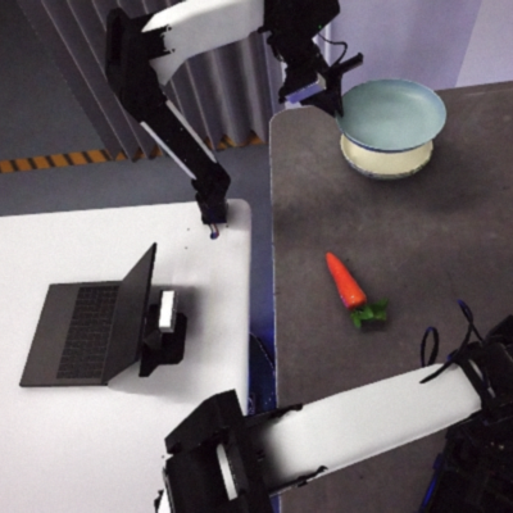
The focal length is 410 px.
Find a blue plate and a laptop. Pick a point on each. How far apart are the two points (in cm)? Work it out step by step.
Blue plate: at (380, 121), depth ≈ 78.7 cm
Laptop: at (78, 346), depth ≈ 80.4 cm
Offset in the image plane ≈ 73.0 cm
Depth offset = 80.4 − 78.7 = 1.7 cm
Total distance = √(offset in the image plane² + depth offset²) = √(73.0² + 1.7²) = 73.0 cm
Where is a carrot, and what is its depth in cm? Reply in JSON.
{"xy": [355, 296], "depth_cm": 74.1}
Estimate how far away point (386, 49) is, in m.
1.652
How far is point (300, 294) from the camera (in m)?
0.805
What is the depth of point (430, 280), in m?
0.777
